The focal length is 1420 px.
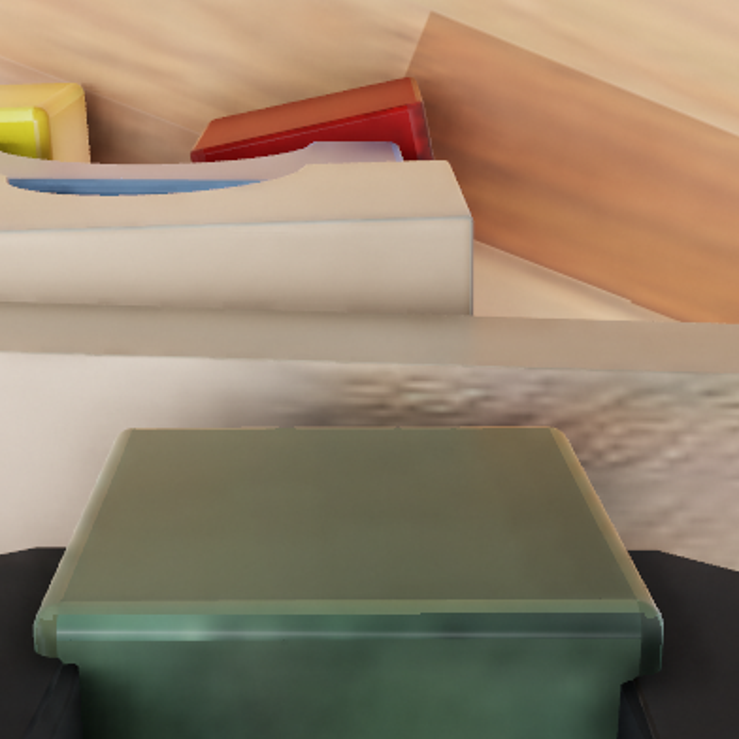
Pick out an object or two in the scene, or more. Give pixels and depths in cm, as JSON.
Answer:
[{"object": "natural wood arch block", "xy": [425, 227], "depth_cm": 11.9}]

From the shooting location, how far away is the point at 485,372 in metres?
0.107

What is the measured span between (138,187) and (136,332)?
1.54 inches

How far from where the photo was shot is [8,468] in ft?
0.356

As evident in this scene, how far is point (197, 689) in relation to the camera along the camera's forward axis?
0.067 metres

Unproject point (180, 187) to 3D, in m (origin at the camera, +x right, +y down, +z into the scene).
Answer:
(-0.020, -0.019, 0.147)

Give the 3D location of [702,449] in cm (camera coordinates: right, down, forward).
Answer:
(2.5, 0.6, 10.9)

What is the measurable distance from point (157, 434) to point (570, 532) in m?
0.029

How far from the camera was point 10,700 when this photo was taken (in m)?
0.062

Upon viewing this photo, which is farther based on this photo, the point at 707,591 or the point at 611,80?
the point at 611,80

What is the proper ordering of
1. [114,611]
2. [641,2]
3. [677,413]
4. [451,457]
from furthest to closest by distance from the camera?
[641,2] → [677,413] → [451,457] → [114,611]

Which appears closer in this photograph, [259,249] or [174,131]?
[259,249]

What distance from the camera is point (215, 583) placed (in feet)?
0.228

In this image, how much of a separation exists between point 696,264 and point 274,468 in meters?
0.139

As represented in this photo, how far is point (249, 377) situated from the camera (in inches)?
4.20

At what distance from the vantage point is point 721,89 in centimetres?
20.4

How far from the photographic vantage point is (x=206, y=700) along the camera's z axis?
0.222 feet
